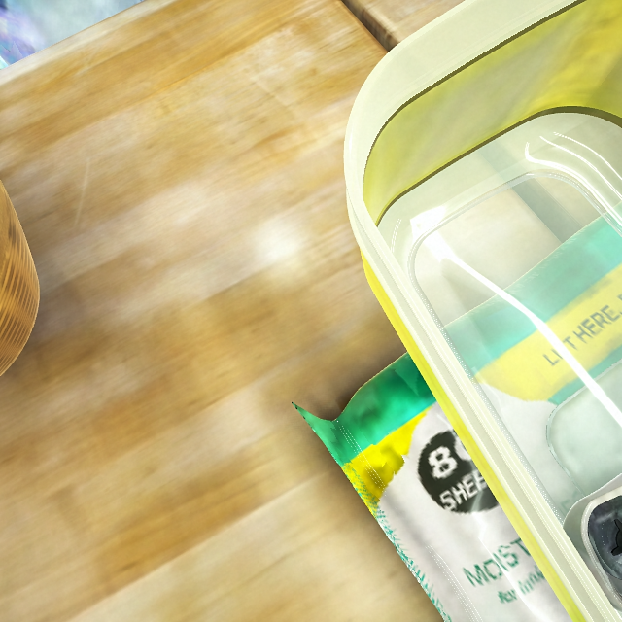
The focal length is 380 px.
Is pixel (x=43, y=366) or is pixel (x=44, y=30) the farther one from the camera? -> Pixel (x=44, y=30)
Need to know if pixel (x=270, y=570) is further from the camera than pixel (x=513, y=618). -> Yep
Which one is closer to the lens, pixel (x=1, y=24) or pixel (x=70, y=166), in this image? -> Pixel (x=70, y=166)
How far is pixel (x=301, y=315) to pixel (x=1, y=24)? -> Approx. 38.5cm
I'd like to know the distance between pixel (x=44, y=30) and pixel (x=513, y=618). -> Approx. 50.0cm
